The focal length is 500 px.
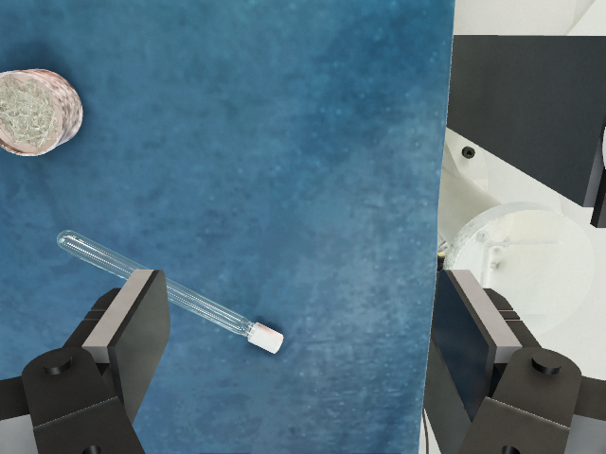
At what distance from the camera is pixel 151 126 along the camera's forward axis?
1.321 feet

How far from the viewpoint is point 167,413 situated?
19.86 inches

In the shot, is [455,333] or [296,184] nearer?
[455,333]

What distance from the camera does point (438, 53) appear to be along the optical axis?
389mm

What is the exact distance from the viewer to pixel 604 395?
93 millimetres

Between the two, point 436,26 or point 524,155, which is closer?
point 436,26

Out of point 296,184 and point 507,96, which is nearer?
point 296,184

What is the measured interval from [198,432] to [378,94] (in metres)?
0.374

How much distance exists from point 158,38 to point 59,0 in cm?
7.4

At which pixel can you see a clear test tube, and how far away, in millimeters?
(239, 321), 452 millimeters

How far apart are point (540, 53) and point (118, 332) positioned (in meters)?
0.538

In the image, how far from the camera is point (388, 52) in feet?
1.271

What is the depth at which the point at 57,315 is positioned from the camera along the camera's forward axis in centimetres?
46.1

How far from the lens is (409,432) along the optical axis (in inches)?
20.53

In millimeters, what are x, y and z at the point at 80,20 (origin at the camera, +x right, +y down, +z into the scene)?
(-165, -153, 374)

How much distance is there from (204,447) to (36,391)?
0.482 meters

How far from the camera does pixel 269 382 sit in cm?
49.4

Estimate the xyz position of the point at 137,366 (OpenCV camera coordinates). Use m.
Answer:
(-0.037, 0.032, 0.114)
